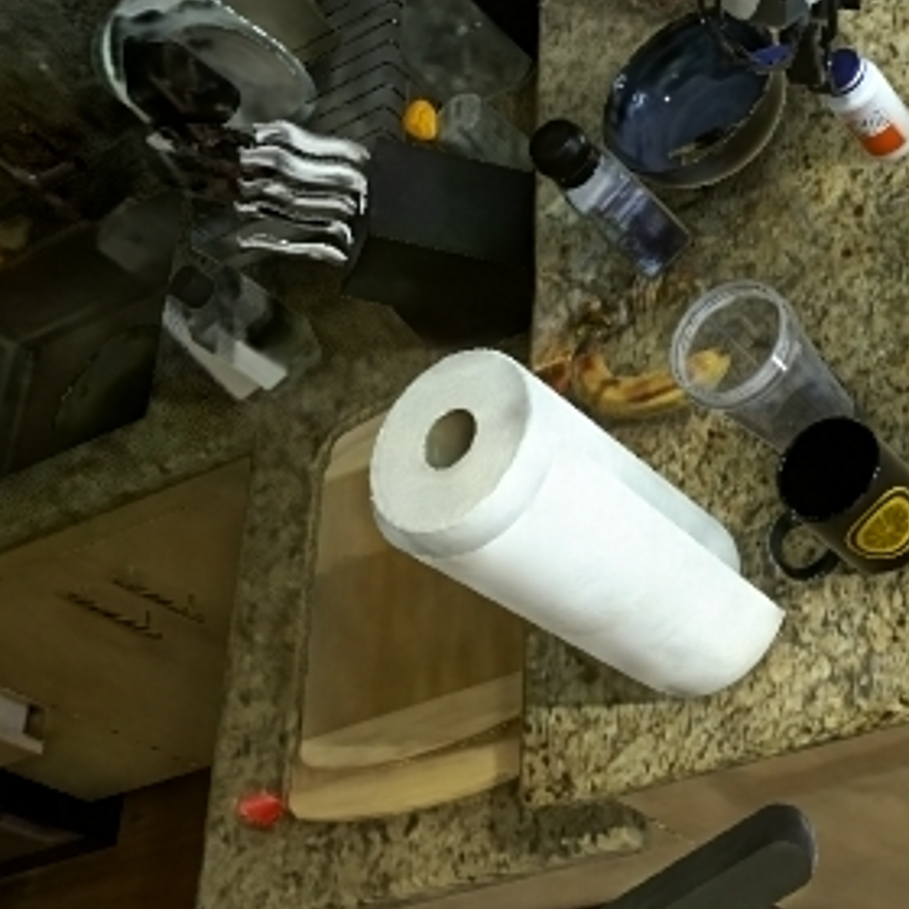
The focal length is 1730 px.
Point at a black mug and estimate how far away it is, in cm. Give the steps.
Position in the image: (865, 514)
Edges: (781, 571), (897, 454)
Apparent size = √((897 - 781)² + (571 - 454)²) = 165 px
Physical size ≈ 12.1 cm
Depth = focal length · physical size / apparent size = 1730 · 12.1 / 165 = 126.9 cm
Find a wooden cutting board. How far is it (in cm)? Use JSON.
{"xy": [352, 793], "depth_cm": 159.5}
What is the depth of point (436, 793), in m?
1.540
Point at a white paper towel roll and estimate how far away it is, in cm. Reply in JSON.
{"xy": [579, 540], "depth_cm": 114.9}
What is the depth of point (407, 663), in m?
1.613
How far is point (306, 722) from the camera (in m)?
1.649
